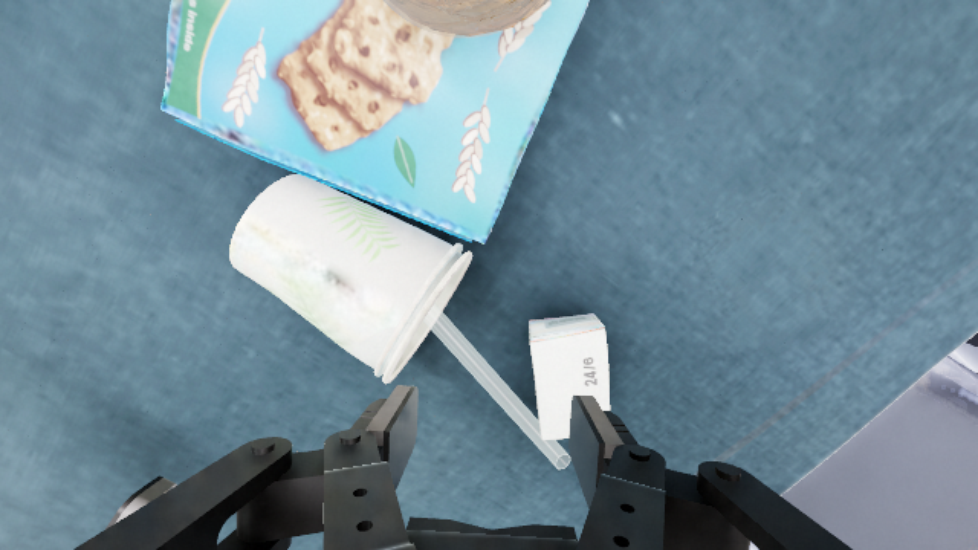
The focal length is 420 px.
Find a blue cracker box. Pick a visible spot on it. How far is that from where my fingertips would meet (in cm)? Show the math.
Where the fingertips would meet: at (493, 421), depth ≈ 14.4 cm
Blue cracker box: at (240, 86), depth ≈ 15.5 cm
Ahead = object depth − fingertip depth = 15.5 − 14.4 = 1.1 cm
Right of the fingertips ≈ -9.4 cm
Down from the fingertips ≈ -12.1 cm
Distance = √(ahead² + right² + down²) = √(1.1² + (-9.4)² + (-12.1)²) = 15.4 cm
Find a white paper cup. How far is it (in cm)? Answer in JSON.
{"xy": [417, 323], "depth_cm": 15.7}
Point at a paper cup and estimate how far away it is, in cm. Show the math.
Location: (353, 268)
Edge pixels: (252, 202), (416, 308)
Span in the image = √((416 − 252)² + (308 − 202)²) = 195 px
True span ≈ 8.0 cm
Depth = focal length × true span ÷ span in the image = 420 × 8.0 ÷ 195 = 17.2 cm
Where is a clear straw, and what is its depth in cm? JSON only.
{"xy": [523, 420], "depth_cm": 23.0}
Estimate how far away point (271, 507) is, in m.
0.093
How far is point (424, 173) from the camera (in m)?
0.159
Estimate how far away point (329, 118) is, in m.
0.156
